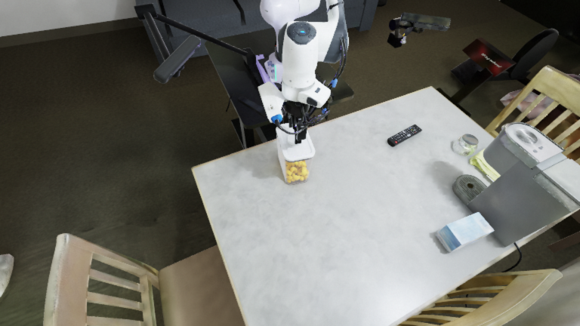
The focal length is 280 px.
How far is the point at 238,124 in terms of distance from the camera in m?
2.08

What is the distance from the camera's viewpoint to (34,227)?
1.66 m

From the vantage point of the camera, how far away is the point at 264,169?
105.0cm

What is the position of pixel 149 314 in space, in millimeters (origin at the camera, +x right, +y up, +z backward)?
(-484, -524, -957)

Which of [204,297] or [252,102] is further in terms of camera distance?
[252,102]

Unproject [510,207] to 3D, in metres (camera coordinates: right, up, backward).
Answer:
(0.664, -0.133, -0.831)

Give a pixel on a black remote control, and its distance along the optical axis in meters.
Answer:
[402,136], 1.142 meters

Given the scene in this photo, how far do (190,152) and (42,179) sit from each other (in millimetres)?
966

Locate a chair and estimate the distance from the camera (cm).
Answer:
(556,87), 126.8 cm

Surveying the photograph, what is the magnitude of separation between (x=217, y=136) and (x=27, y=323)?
4.787 ft

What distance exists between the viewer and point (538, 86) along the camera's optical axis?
131.7 centimetres

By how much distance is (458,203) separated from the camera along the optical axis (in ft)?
3.25

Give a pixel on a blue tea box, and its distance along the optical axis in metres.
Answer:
(458, 233), 0.836 metres

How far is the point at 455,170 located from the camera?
1.08 metres

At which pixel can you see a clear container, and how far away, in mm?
(300, 168), 935 mm

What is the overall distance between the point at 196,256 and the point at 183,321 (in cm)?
23.5

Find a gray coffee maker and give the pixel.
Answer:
[540,169]

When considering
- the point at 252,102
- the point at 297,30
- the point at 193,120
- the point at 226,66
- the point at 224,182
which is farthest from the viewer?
the point at 193,120

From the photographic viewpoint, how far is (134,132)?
2.13 metres

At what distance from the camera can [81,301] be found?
71.1 centimetres

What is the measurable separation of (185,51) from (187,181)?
4.326 ft

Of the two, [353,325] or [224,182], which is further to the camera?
[224,182]
